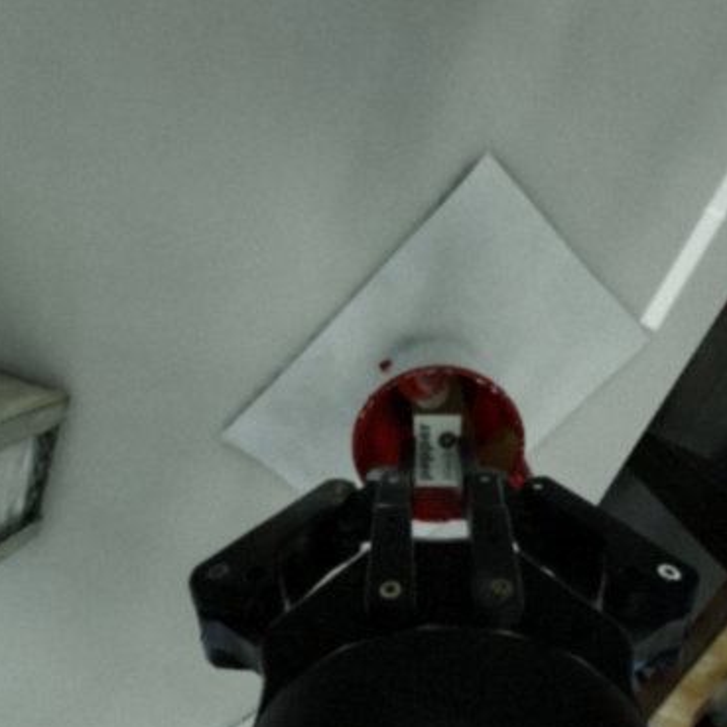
Comparing pixel (174, 507) with the pepper packet at (442, 444), the object at greater depth is pixel (174, 507).
As for pixel (290, 479) and pixel (255, 144), the farther away is pixel (290, 479).
The distance between the camera and pixel (527, 34) comes out to 10in.
The depth of pixel (395, 121) is 11in.
The vector from pixel (406, 643) to the pepper packet at (442, 444) has a length of 5in.
Of the pair pixel (523, 261) and pixel (406, 643), the one farther out is pixel (523, 261).
The distance separating pixel (255, 144) and pixel (527, 34) is roughly 7in.
Between pixel (290, 479) and pixel (395, 121), the distance is 11in.
